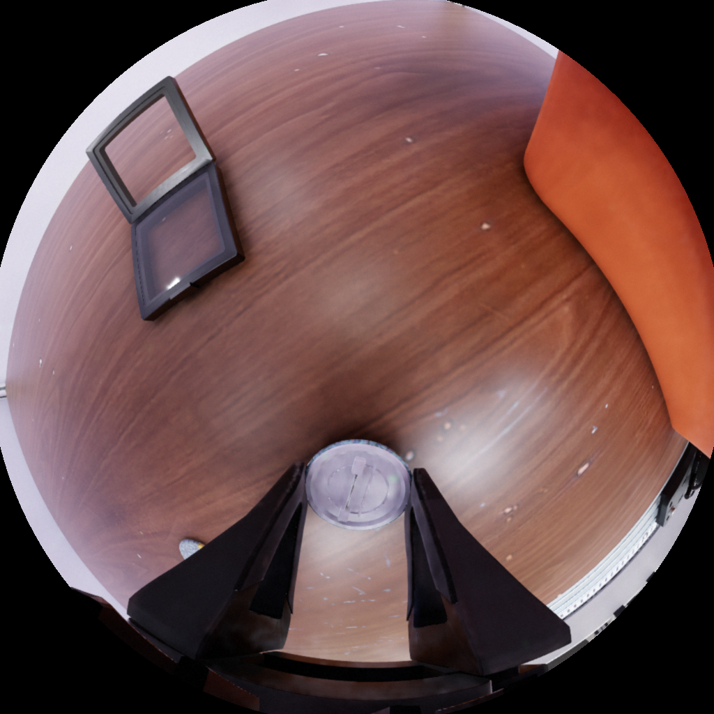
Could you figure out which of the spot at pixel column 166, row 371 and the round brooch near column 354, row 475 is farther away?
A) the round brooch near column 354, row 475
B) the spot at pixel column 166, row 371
B
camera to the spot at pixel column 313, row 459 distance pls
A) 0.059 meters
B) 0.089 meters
B
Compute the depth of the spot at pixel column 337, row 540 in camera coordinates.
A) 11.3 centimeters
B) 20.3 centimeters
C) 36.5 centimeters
A
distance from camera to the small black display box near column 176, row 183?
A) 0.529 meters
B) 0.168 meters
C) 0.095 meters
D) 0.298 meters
C
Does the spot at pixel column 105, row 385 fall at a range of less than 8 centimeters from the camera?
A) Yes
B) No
B
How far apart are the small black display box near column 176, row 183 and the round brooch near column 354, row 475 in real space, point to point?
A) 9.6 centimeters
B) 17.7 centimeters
B
